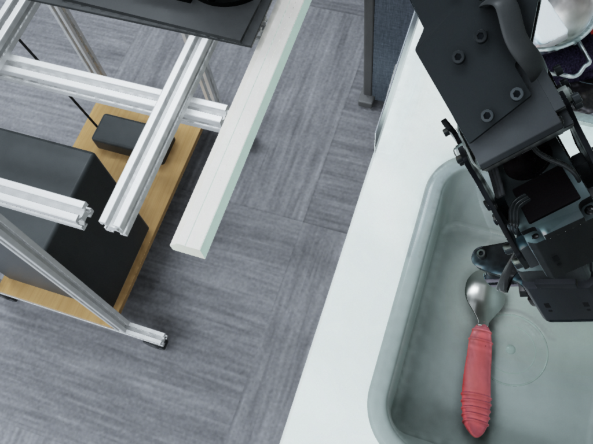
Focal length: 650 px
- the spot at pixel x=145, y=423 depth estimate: 1.09 meters.
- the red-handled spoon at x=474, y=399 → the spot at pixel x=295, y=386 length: 0.63 meters.
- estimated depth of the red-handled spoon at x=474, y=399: 0.49 meters.
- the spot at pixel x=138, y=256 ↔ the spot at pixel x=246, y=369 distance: 0.27 meters.
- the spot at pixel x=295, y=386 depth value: 1.09 meters.
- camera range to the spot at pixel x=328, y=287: 1.16 meters.
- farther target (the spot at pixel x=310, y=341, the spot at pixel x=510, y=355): The spot at pixel x=310, y=341.
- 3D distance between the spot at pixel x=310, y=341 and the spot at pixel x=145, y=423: 0.31 meters.
